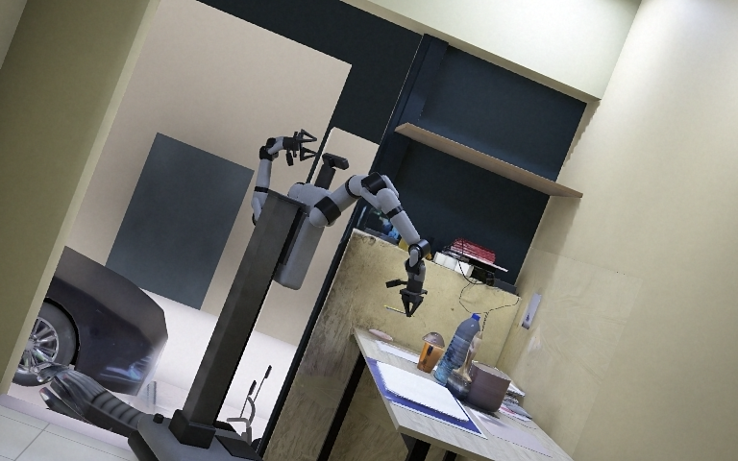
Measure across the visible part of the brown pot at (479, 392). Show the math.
Actual size ≈ 12.1 cm
Edge pixels: (471, 381), (505, 395)
Size in pixels = √((505 - 471)² + (395 - 381)²) = 37 px
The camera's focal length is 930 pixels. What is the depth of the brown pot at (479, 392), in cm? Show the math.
Depth = focal length × actual size / size in pixels = 930 × 12.1 / 37 = 304.1 cm
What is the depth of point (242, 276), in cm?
358.6
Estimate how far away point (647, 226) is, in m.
3.010
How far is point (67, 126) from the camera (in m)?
3.793
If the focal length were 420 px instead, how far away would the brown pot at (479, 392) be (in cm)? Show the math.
Depth = focal length × actual size / size in pixels = 420 × 12.1 / 37 = 137.4 cm
